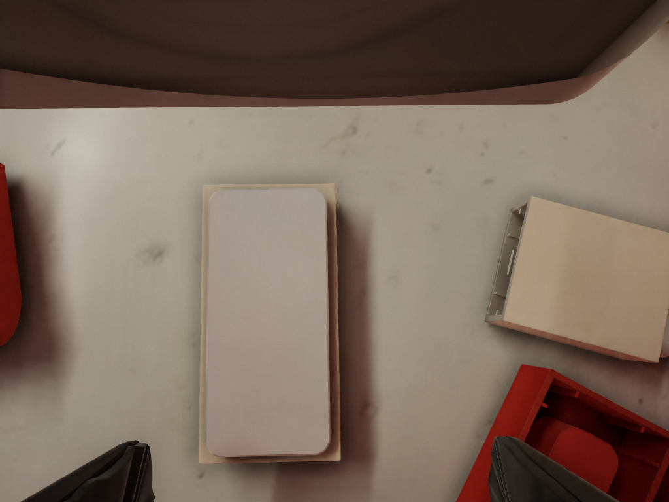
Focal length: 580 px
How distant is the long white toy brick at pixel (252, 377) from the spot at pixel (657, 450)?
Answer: 92 millimeters.
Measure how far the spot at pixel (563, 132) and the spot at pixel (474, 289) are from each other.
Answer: 51 millimeters.
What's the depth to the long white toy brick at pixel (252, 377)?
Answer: 126 millimeters.
